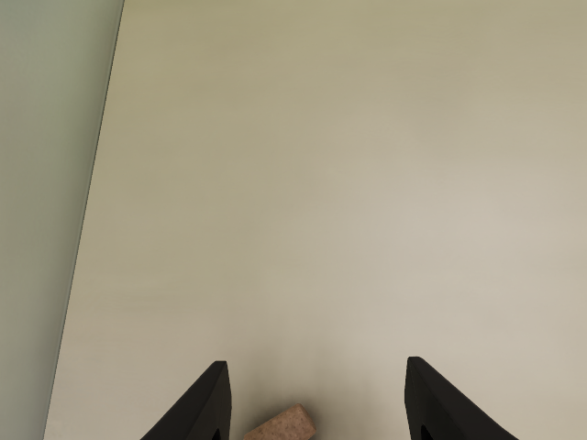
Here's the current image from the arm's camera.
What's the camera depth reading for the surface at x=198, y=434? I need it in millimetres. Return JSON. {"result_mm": 78}
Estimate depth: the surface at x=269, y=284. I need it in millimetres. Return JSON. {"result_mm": 257}
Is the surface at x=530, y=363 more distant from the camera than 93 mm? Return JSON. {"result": true}
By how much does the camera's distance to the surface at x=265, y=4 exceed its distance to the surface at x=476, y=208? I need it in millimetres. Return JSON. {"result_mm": 56}
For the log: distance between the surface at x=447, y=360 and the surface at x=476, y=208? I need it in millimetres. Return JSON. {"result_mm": 84}
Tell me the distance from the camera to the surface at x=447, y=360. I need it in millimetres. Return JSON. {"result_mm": 230}
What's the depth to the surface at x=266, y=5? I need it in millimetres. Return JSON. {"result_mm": 299}
